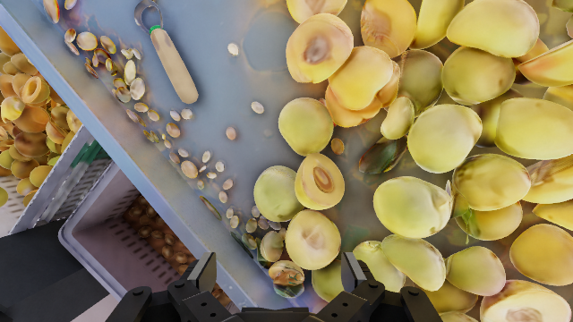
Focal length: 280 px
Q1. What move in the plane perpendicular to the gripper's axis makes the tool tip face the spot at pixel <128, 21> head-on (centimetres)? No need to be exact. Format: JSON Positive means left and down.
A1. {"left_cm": 18, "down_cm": -22}

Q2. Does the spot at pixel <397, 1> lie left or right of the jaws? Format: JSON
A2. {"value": "right"}

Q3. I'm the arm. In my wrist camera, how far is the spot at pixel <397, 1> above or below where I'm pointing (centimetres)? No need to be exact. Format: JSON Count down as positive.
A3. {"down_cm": -20}

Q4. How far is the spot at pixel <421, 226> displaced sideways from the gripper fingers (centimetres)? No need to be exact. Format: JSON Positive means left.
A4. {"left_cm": -12}

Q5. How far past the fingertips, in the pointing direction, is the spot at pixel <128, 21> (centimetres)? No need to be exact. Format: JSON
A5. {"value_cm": 16}

